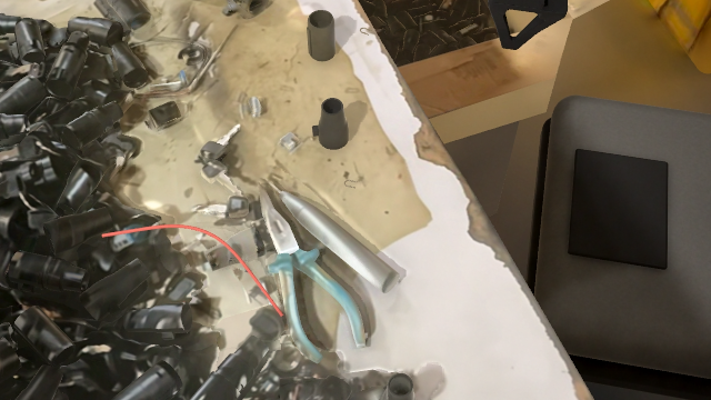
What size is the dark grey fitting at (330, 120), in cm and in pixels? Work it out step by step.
True size ~ 4.6 cm
Opposite edges: (330, 97), (330, 150)
Size in pixels = 150 - 97 = 53 px
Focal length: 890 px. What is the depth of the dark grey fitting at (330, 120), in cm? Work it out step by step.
Depth = focal length * true size / size in pixels = 890 * 4.6 / 53 = 77.2 cm
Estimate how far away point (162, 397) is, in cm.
60.1
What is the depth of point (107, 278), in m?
0.65
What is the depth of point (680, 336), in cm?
128.9
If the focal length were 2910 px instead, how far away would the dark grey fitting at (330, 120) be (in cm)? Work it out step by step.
Depth = focal length * true size / size in pixels = 2910 * 4.6 / 53 = 252.6 cm
